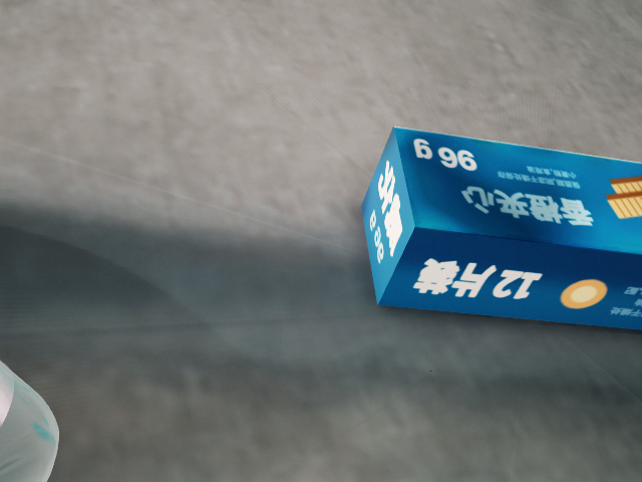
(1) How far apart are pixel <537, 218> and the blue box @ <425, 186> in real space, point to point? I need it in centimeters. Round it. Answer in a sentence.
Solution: The segment joining pixel <537, 218> and the blue box @ <425, 186> has a length of 4 cm.
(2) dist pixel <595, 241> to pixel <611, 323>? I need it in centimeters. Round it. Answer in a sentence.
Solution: Pixel <595, 241> and pixel <611, 323> sit about 5 cm from each other.
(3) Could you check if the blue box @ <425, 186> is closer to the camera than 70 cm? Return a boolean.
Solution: true
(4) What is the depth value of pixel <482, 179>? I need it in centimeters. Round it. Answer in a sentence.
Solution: Looking through the camera, pixel <482, 179> is about 37 cm away.
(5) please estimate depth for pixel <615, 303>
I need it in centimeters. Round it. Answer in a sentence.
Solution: Judging by eye, pixel <615, 303> is 39 cm from the camera.
